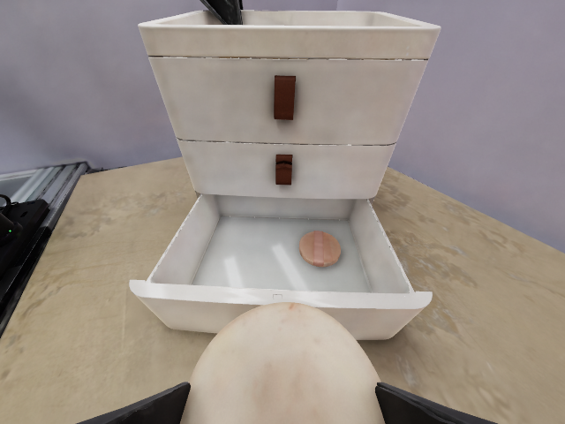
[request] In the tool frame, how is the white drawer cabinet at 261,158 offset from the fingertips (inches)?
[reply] The fingertips will meet the white drawer cabinet at 261,158 after a gripper-frame move of 1.0 inches left, 4.3 inches up and 6.6 inches forward.
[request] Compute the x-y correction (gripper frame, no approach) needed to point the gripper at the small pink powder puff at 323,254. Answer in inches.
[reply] The in-plane displacement from the gripper axis to the small pink powder puff at 323,254 amounts to 2.2 inches right and 0.7 inches down.
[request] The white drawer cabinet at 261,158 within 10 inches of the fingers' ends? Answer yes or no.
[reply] Yes.
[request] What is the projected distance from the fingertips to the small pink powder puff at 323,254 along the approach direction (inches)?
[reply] The fingertips would draw even with the small pink powder puff at 323,254 after a forward move of 7.1 inches.
